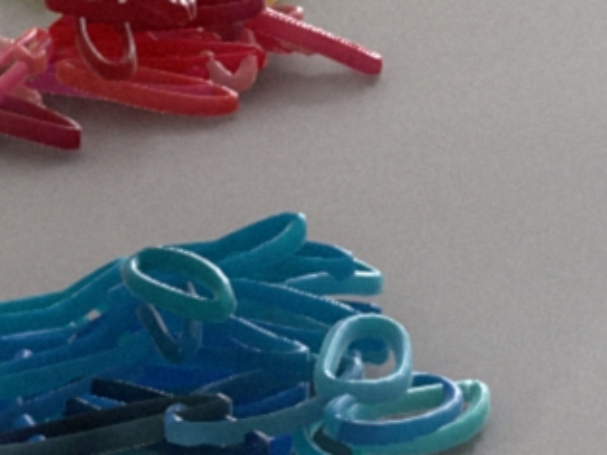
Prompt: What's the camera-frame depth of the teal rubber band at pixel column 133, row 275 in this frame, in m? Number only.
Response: 0.476

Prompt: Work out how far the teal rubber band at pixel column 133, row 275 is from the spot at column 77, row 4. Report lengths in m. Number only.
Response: 0.105

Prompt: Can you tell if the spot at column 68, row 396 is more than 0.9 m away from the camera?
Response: No

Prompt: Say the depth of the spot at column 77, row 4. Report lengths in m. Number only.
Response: 0.576

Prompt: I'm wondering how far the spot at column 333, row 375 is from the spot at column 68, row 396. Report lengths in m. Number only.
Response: 0.026

